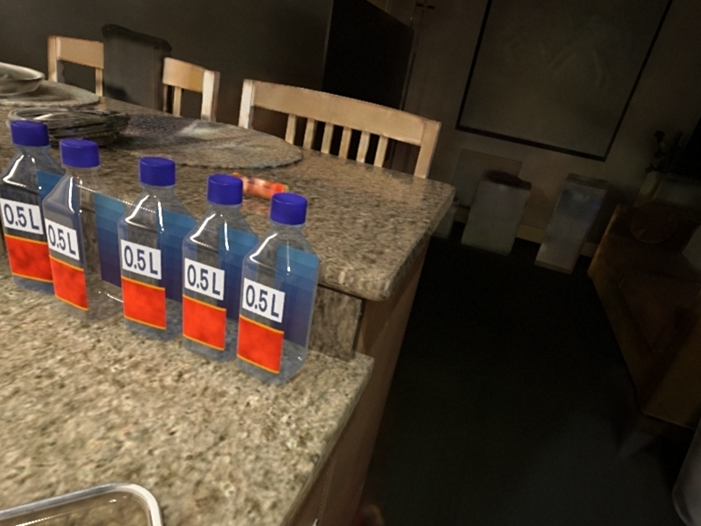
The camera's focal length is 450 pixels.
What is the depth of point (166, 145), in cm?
70.3
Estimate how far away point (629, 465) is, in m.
1.697
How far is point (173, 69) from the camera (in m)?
1.080
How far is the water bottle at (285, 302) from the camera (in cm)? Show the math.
True size ≈ 7.0 cm
Opposite edges: (240, 296), (314, 307)
Apparent size = √((314 − 240)² + (307 − 296)²) = 75 px
Depth = focal length × true size ÷ apparent size = 450 × 7.0 ÷ 75 = 42.0 cm
